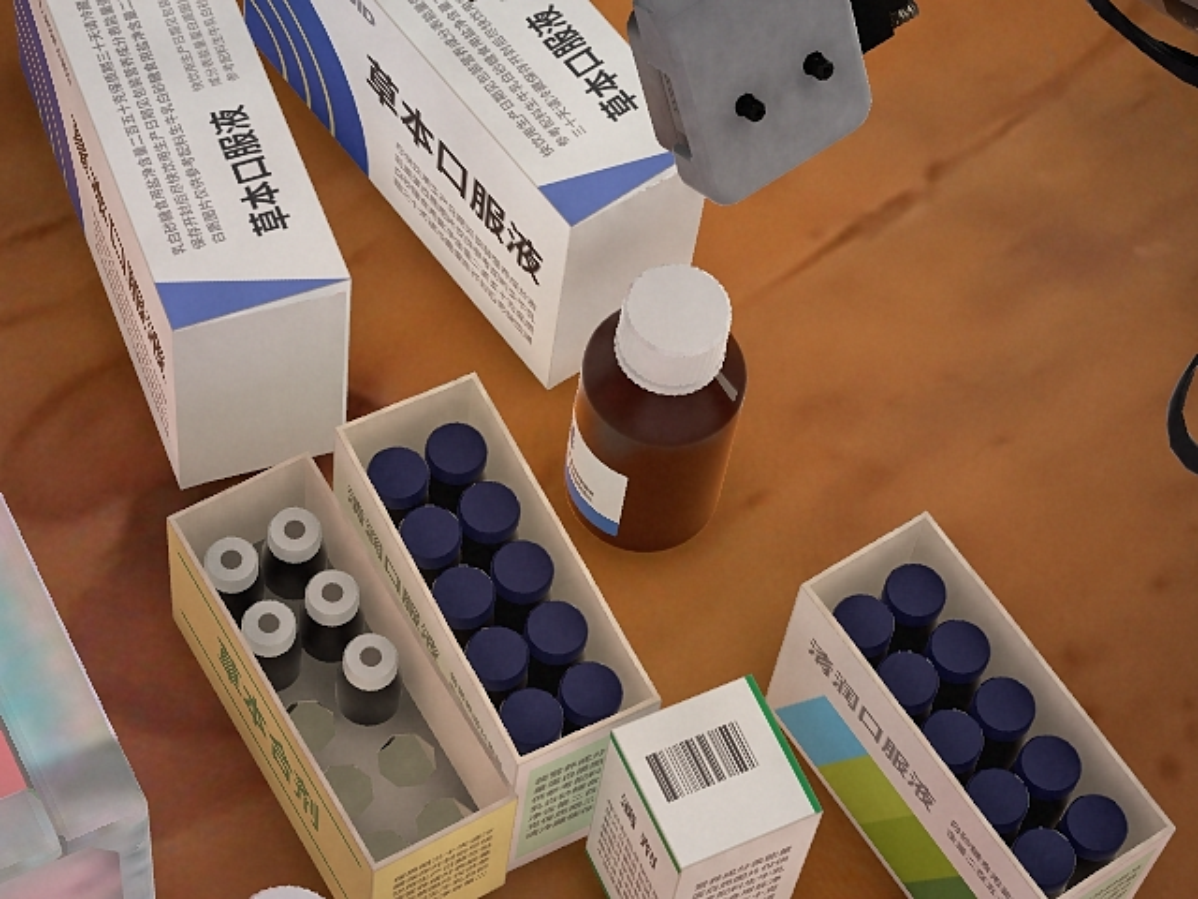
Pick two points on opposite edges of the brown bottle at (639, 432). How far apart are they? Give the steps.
True size ≈ 4.2 cm
Opposite edges: (571, 419), (729, 451)
Size in the image = √((729 - 571)² + (451 - 419)²) = 161 px
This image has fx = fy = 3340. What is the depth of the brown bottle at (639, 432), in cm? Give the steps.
Distance = focal length · true size / size in the image = 3340 · 4.2 / 161 = 87.1 cm
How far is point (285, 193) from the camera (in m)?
0.85
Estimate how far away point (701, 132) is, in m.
0.77
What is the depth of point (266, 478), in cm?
84.6
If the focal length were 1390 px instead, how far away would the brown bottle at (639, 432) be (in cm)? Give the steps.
Distance = focal length · true size / size in the image = 1390 · 4.2 / 161 = 36.3 cm
